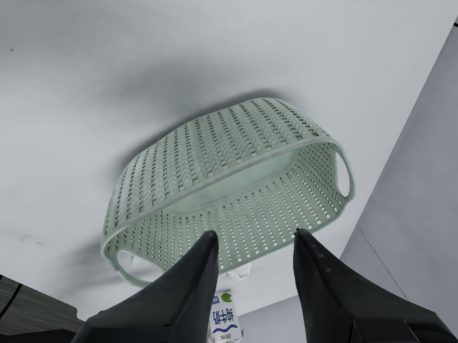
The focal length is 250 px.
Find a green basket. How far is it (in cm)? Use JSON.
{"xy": [231, 150], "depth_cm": 18.2}
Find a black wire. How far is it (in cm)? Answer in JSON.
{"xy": [8, 304], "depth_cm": 49.6}
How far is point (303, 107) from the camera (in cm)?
27.4
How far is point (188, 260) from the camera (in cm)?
9.0
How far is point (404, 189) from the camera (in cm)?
38.9
